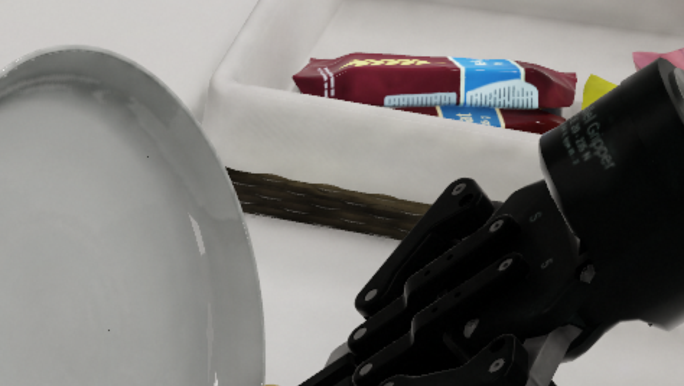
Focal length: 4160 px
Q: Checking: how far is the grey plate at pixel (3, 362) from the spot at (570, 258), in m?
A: 0.18 meters.
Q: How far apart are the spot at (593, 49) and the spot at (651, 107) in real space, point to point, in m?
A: 0.43 meters.
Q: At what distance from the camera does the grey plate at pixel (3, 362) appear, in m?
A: 1.27 meters.
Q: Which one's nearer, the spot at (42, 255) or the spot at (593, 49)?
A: The spot at (42, 255).
